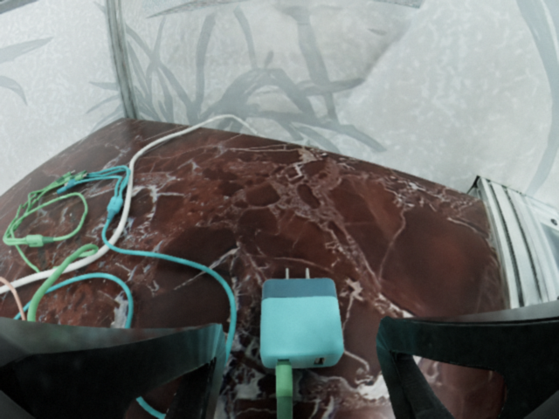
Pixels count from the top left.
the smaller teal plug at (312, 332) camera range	10.8 cm.
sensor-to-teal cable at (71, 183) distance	24.9 cm.
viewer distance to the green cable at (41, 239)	16.1 cm.
